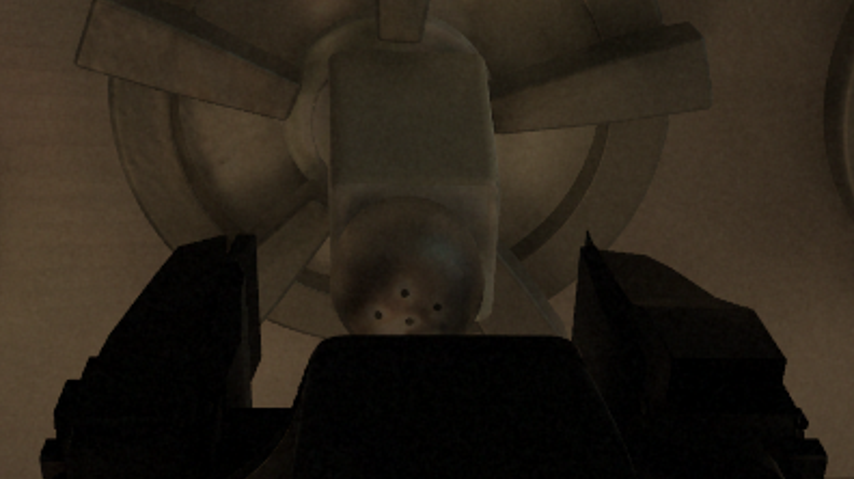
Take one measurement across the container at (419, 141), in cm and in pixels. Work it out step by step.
Physical size ≈ 3.0 cm
Opposite edges: (327, 193), (499, 193)
Apparent size = 499 − 327 = 172 px
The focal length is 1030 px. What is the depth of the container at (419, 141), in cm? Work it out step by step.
Depth = focal length × physical size / apparent size = 1030 × 3.0 / 172 = 18.0 cm
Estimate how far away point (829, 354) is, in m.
0.276
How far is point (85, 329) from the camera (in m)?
0.274
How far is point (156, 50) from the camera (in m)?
0.218
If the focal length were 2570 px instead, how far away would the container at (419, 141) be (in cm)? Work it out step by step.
Depth = focal length × physical size / apparent size = 2570 × 3.0 / 172 = 44.8 cm
